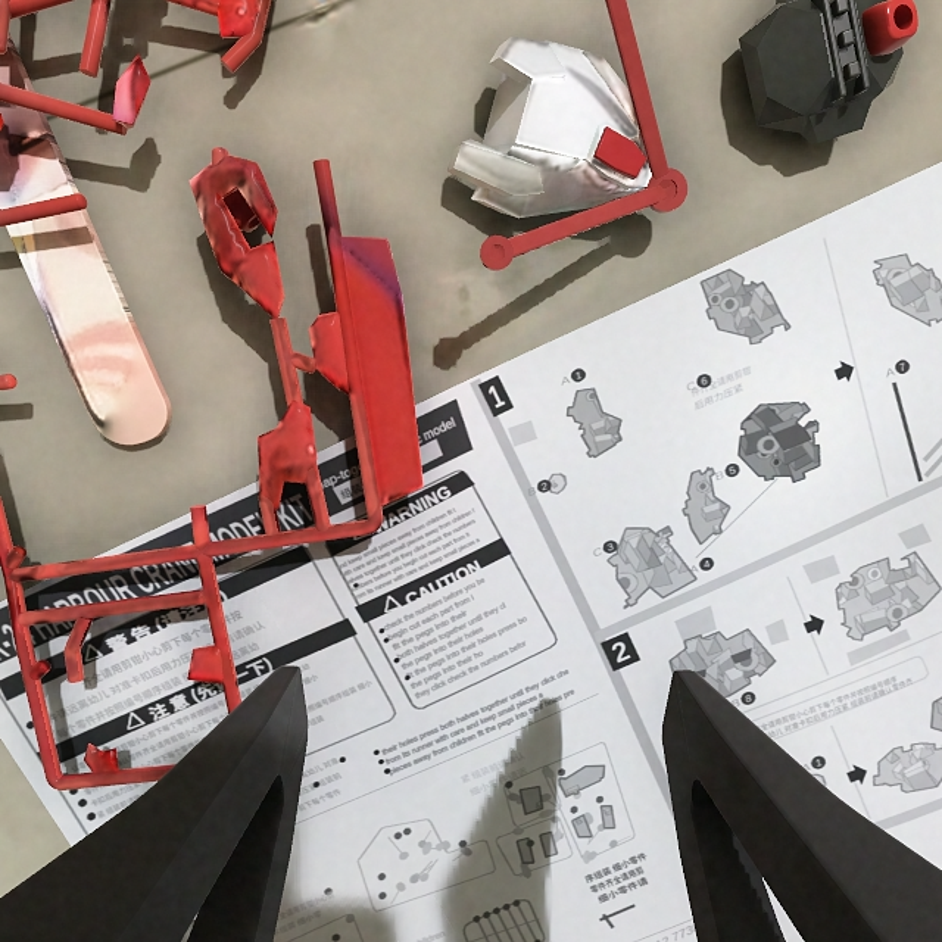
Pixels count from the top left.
Find: distance between gripper tips and the black torso assembly @ <836, 66>. (Unit: meters) 0.117 m.
Find: distance between gripper tips and the nail file @ <83, 314>. (Unit: meters) 0.102 m.
Find: distance between gripper tips and the red parts runner @ <359, 327>. (Unit: meters) 0.065 m.
